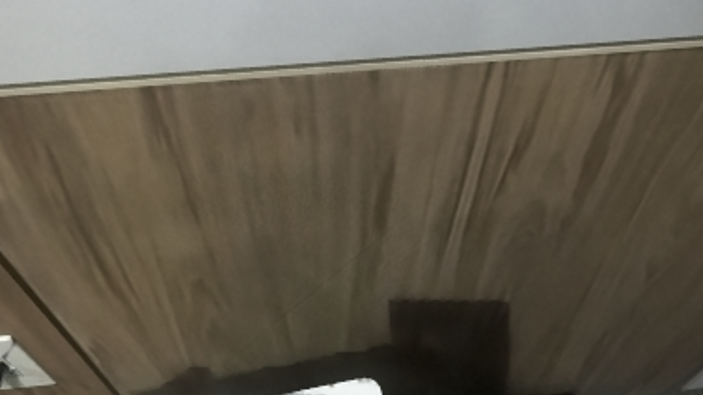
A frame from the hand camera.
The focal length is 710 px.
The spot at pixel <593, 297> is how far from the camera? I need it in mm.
Approximately 883 mm.
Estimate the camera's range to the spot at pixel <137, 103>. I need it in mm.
Approximately 516 mm.
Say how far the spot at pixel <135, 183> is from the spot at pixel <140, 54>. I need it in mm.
Approximately 149 mm.
